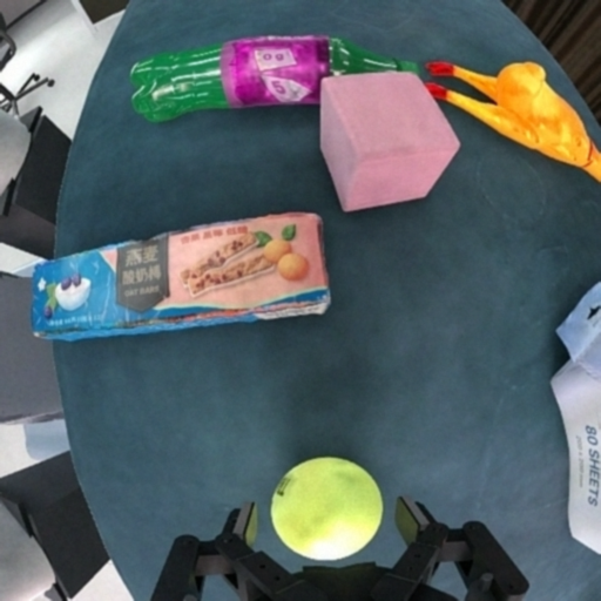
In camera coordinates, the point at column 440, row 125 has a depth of 0.146 meters.
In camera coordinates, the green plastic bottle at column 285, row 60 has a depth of 0.170 meters.
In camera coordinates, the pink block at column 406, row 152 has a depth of 0.144 meters.
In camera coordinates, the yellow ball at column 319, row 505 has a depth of 0.127 meters.
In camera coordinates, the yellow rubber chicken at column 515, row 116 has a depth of 0.191 meters.
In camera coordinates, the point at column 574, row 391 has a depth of 0.160 meters.
